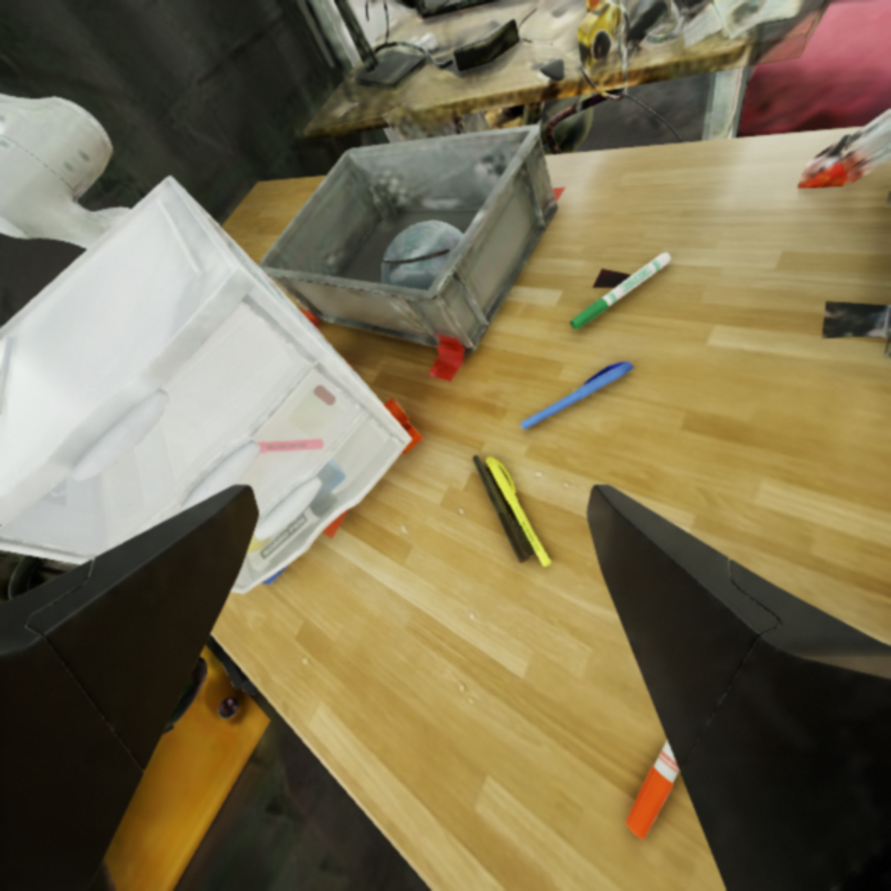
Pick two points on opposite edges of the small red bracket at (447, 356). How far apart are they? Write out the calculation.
True size ≈ 5.9 cm
Edge pixels: (443, 379), (452, 337)
Size in pixels = √((452 − 443)² + (379 − 337)²) = 43 px
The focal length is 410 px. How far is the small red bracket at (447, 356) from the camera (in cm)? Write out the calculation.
Depth = focal length × true size ÷ size in pixels = 410 × 5.9 ÷ 43 = 56.3 cm
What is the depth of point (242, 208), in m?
1.160
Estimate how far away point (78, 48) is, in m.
0.893
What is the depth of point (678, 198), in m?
0.542
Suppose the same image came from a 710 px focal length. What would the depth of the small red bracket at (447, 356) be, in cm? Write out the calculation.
Depth = focal length × true size ÷ size in pixels = 710 × 5.9 ÷ 43 = 97.4 cm
